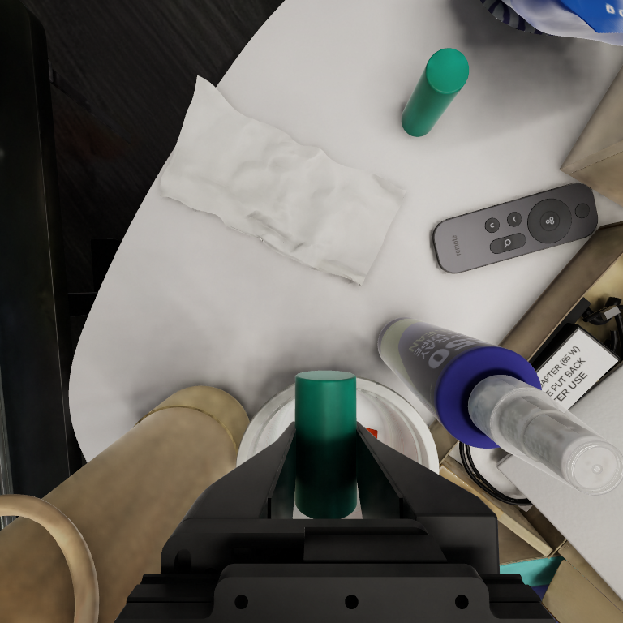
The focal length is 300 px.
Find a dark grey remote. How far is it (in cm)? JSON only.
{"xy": [457, 253], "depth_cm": 26.5}
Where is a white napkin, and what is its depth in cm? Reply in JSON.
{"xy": [322, 211], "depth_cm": 26.3}
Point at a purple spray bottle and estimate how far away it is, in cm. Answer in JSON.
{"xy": [445, 384], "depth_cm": 14.1}
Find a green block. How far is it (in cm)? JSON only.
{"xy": [315, 403], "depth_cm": 13.0}
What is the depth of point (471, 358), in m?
0.140
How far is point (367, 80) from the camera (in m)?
0.260
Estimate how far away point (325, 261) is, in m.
0.271
